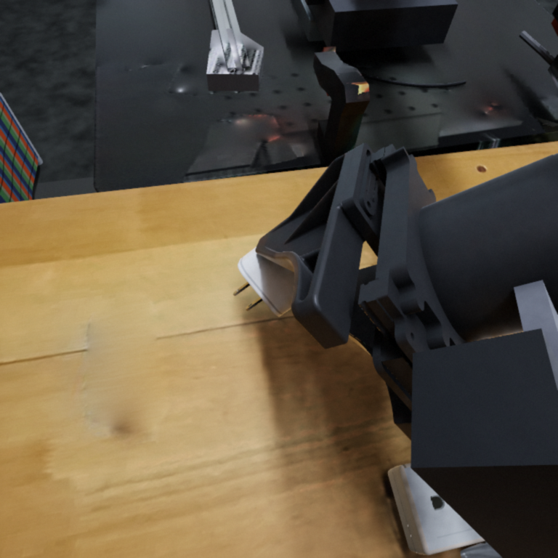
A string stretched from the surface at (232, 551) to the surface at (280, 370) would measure 4 in.
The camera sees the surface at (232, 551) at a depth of 8 in.
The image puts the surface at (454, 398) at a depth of 3 in.
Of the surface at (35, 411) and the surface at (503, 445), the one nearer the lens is the surface at (503, 445).
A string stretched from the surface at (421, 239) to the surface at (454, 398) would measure 3 in.
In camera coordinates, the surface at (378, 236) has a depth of 6 in.
